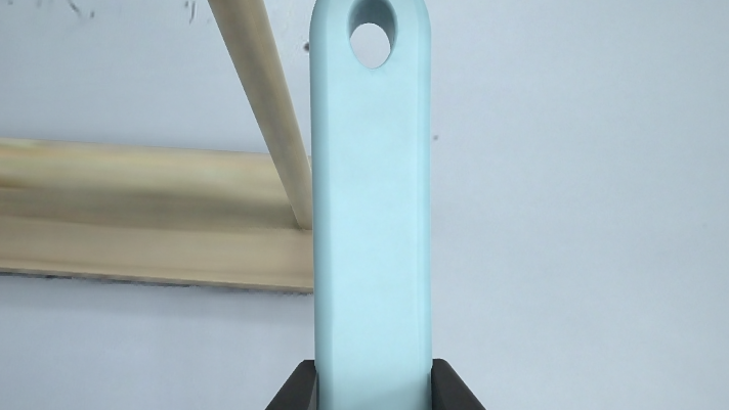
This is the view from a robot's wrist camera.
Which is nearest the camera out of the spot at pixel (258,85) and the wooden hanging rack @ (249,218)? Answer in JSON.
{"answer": "spot at pixel (258,85)"}
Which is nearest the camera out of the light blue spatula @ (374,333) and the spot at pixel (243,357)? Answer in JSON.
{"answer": "light blue spatula @ (374,333)"}
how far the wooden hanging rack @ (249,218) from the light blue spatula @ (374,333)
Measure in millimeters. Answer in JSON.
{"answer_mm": 253}
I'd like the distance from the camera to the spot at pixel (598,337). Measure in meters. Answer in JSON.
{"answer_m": 0.332}
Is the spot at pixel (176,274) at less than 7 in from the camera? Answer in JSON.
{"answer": false}
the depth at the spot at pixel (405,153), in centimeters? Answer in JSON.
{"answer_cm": 10.6}
